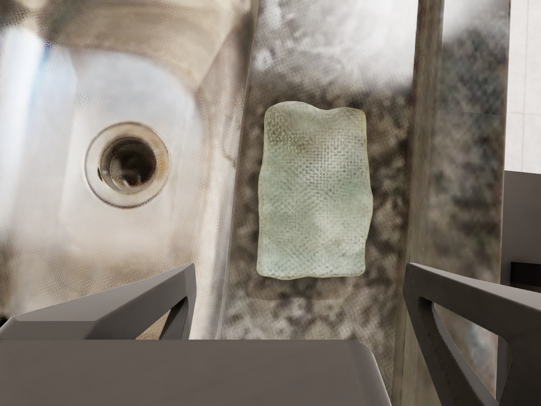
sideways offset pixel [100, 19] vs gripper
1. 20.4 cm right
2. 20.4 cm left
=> 2. 20.4 cm left
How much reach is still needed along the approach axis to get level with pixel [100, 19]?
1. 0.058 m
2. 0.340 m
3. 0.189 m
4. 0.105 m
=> 2. 0.340 m
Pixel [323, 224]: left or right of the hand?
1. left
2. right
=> 2. right
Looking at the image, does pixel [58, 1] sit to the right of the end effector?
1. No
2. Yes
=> 1. No
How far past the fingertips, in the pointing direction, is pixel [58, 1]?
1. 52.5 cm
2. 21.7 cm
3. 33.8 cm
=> 3. 33.8 cm
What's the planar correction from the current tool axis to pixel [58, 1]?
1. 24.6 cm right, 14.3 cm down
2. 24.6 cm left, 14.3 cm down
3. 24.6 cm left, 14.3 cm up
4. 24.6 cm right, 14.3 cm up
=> 3. 24.6 cm left, 14.3 cm up
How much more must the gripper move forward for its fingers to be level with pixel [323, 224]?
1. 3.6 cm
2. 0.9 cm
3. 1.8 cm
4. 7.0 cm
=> 4. 7.0 cm
